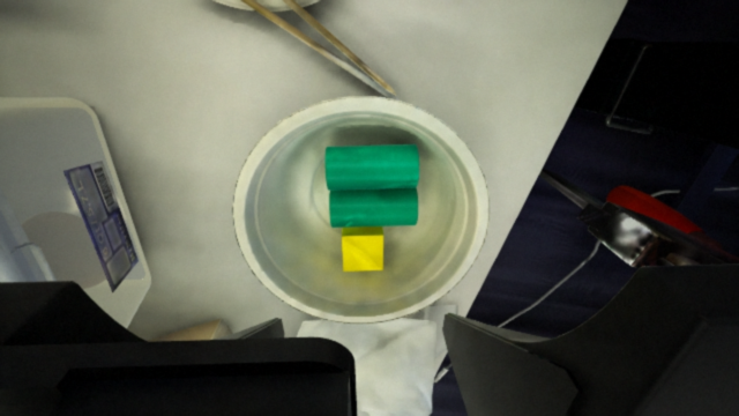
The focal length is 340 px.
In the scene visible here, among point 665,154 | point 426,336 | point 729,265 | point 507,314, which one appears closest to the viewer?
point 729,265

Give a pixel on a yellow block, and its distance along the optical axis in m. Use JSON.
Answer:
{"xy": [356, 239], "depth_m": 0.236}

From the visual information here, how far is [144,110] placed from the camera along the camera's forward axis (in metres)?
0.230

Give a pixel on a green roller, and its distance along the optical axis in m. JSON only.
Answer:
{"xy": [378, 175], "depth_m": 0.217}

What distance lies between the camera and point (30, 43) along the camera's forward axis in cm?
21.1

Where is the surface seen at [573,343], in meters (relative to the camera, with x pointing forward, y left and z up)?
(0.067, -0.040, -0.027)

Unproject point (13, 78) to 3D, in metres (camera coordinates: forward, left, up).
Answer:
(0.219, 0.229, 0.083)

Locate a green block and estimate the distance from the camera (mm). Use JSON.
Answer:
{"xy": [367, 210], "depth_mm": 228}

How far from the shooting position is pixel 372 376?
0.297 meters

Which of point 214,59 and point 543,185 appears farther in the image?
point 543,185

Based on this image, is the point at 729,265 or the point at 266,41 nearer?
the point at 729,265

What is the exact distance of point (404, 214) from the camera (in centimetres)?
23.0

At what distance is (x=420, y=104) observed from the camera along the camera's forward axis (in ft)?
0.769

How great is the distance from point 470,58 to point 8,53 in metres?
0.291

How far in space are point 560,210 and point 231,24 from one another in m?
1.172

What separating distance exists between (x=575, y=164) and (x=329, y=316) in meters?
1.080

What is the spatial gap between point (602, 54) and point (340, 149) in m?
0.341

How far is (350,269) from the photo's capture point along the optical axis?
0.247 m

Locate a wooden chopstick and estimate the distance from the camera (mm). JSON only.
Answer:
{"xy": [335, 39], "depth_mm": 196}

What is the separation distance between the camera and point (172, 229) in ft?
0.887

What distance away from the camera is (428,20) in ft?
0.696
